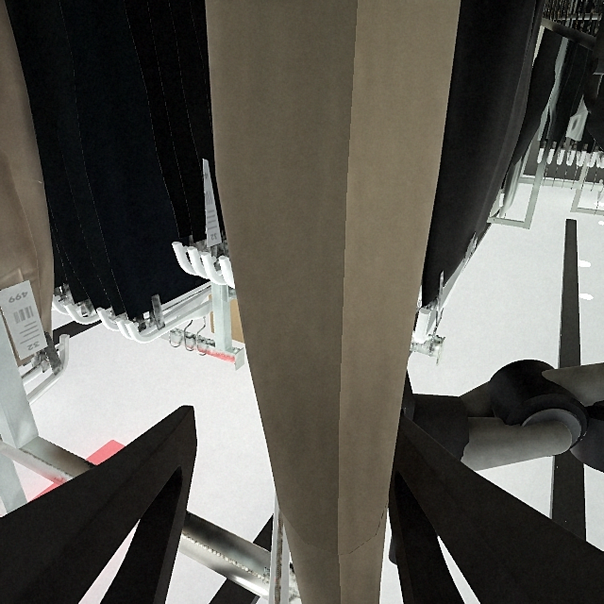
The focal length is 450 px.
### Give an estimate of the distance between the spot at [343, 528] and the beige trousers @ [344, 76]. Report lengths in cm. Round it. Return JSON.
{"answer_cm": 5}

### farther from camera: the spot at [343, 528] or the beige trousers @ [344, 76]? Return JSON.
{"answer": "spot at [343, 528]"}

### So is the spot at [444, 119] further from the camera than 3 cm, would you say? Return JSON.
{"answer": true}

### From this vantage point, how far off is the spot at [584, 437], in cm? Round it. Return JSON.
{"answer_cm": 33}

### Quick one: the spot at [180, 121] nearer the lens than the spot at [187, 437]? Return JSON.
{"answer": false}

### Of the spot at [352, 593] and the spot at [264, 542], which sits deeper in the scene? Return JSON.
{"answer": "spot at [264, 542]"}

